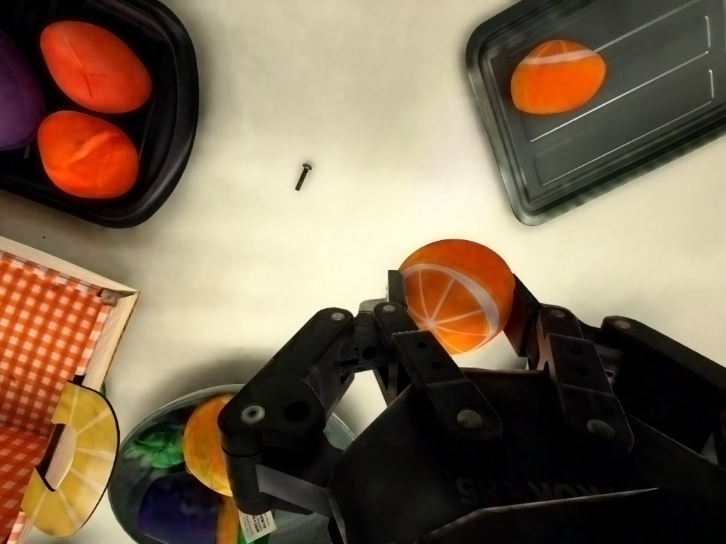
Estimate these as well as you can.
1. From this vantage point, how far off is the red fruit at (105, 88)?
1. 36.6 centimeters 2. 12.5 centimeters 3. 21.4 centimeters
3.
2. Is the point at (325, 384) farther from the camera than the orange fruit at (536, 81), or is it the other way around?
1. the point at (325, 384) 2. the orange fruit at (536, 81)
2.
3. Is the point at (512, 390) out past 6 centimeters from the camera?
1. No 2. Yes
2.
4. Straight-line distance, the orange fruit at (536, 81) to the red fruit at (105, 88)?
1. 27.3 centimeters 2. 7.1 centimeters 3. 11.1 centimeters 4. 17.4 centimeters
1.
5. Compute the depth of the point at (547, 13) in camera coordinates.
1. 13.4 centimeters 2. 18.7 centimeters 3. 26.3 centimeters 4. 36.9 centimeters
3.
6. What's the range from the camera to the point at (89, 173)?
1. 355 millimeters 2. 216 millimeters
2.
